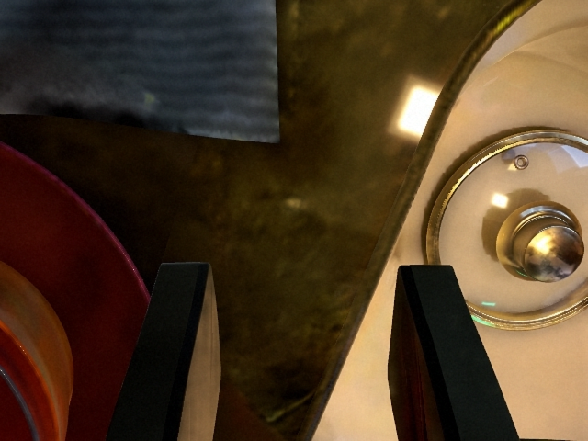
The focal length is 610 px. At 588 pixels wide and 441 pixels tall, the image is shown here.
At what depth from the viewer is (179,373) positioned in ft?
0.207

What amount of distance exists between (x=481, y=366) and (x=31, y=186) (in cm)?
19.7

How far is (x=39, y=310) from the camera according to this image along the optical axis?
0.219 metres

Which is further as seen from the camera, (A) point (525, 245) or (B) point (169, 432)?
(A) point (525, 245)

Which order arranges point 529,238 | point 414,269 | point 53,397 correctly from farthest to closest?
1. point 529,238
2. point 53,397
3. point 414,269

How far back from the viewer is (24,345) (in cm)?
19.0

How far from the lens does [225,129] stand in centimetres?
21.9

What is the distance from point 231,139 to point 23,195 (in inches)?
3.12

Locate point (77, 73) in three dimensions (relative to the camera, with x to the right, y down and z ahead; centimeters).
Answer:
(-7.5, -5.1, 21.2)

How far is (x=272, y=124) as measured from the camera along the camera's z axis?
0.718ft

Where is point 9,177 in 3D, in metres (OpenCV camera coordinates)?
(-0.103, -0.015, 0.222)

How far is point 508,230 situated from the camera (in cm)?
42.3

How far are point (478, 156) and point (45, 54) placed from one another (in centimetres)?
29.9

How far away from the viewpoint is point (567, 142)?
42.1 cm

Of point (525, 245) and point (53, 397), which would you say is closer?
point (53, 397)

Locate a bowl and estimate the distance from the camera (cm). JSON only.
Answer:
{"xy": [47, 345], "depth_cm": 20.5}

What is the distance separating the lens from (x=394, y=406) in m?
0.084

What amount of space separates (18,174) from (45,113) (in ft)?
0.078
